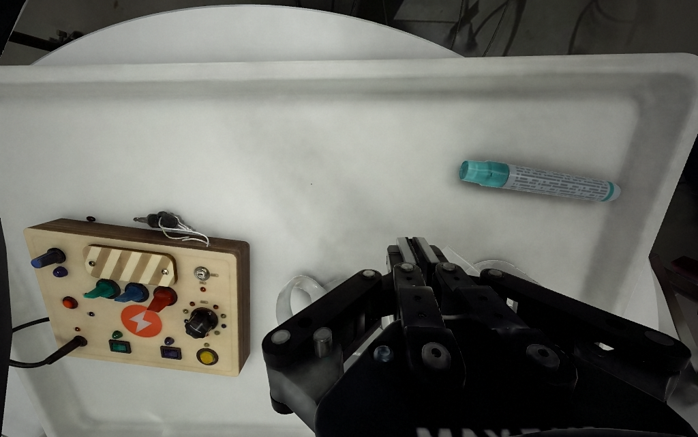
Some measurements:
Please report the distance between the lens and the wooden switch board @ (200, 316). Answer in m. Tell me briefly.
0.251 m or so.
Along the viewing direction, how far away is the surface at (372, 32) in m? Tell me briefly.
The depth is 0.210 m.
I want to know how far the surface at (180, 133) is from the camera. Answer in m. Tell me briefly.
Approximately 0.236 m.
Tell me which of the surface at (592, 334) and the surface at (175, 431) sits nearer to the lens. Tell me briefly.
That would be the surface at (592, 334).
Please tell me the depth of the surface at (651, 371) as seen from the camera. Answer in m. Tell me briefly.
Close to 0.076 m.
